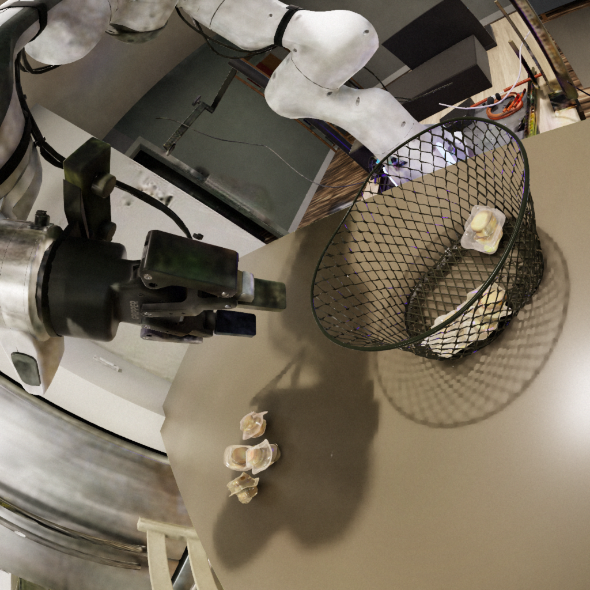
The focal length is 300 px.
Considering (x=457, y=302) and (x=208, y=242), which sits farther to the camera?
(x=208, y=242)

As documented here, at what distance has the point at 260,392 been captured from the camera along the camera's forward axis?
46.2 cm

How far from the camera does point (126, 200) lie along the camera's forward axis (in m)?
1.42

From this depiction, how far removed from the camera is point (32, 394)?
659mm

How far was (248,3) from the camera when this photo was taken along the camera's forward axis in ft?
1.03

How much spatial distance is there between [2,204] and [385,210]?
18.02 inches

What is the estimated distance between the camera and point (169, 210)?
0.29 meters

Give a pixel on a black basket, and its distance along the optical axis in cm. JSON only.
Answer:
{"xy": [513, 232], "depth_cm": 11.8}

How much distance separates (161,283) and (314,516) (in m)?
0.26

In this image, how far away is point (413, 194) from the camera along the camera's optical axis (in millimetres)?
385

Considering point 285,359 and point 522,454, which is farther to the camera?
point 285,359

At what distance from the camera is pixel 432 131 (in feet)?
1.61

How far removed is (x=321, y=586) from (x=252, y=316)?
0.27m

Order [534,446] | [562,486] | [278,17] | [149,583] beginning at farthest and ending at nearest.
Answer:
[149,583], [278,17], [534,446], [562,486]

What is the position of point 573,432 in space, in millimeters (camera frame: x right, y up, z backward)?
(173, -86, -118)

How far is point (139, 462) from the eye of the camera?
0.75 meters

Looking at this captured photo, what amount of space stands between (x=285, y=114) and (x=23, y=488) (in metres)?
1.24

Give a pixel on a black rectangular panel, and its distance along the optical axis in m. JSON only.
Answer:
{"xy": [440, 20], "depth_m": 0.640}

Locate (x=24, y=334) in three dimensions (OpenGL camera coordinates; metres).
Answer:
(-0.182, -0.026, -0.146)

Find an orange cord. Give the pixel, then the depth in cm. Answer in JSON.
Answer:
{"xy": [506, 110], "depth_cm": 48.8}
